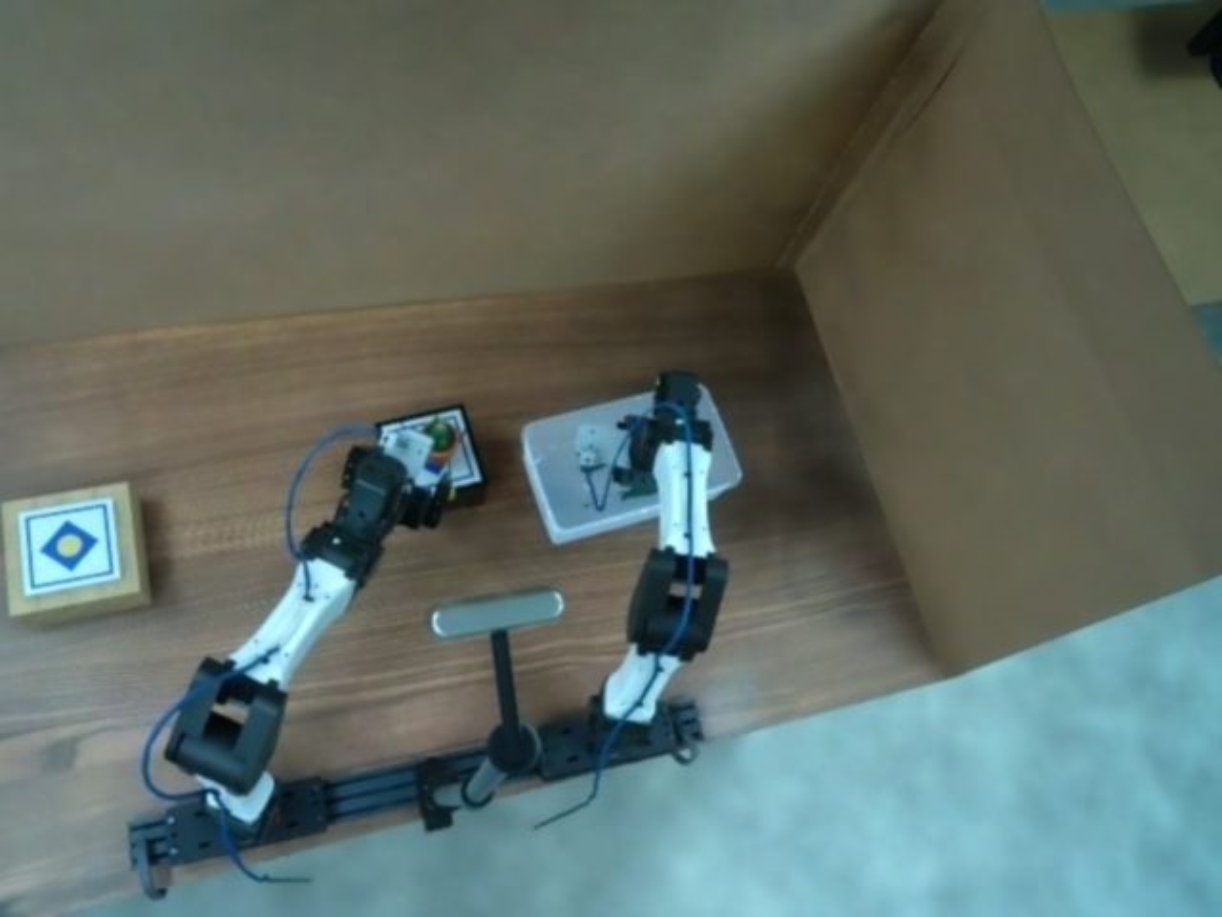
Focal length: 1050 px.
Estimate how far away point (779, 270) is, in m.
1.932
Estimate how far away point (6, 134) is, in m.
1.213
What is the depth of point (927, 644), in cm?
170.8
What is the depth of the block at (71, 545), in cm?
147.0
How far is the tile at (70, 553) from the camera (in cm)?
151.8
